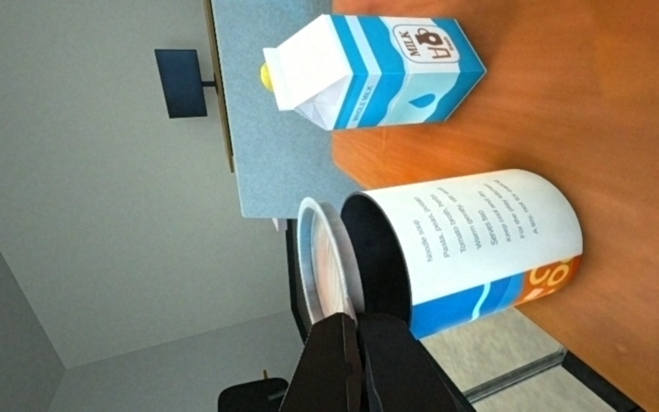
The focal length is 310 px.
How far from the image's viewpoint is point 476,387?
608 mm

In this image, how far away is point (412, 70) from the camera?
139mm

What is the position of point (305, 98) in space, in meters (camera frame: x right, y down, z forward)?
(-0.010, -0.047, 0.135)

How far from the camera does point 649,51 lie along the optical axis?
96 millimetres

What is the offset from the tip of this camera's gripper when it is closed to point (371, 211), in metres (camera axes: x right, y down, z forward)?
(0.013, -0.040, 0.060)

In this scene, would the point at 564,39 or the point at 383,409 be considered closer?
the point at 383,409

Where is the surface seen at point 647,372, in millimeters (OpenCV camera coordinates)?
(114, 60, 110)

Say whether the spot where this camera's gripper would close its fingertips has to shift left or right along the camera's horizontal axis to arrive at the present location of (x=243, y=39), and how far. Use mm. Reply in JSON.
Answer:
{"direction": "left", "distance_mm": 130}

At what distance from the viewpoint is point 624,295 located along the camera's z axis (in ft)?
0.369

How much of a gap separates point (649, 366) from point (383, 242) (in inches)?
4.21

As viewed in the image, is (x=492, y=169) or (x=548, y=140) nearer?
(x=548, y=140)

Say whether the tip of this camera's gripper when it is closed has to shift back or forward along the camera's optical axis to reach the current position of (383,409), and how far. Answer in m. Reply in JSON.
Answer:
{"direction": "back", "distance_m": 0.033}

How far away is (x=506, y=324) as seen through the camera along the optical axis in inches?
39.40

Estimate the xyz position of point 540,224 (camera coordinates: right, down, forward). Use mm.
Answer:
(80, 7, 116)

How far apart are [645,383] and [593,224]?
0.059 metres

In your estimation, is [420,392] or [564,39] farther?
[564,39]

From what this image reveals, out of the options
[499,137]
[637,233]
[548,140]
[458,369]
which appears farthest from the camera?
[458,369]

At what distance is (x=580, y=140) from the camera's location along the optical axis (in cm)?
11.8

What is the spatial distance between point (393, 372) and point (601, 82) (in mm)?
123

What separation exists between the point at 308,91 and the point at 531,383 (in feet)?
3.900

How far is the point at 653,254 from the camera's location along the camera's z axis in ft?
0.338

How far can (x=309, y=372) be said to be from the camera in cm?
7.0

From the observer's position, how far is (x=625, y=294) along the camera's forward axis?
4.42 inches

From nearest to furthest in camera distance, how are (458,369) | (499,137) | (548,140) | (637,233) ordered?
1. (637,233)
2. (548,140)
3. (499,137)
4. (458,369)

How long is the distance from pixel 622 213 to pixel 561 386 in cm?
104.9

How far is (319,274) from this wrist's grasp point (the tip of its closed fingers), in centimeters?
5.1

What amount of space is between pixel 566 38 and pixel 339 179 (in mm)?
402
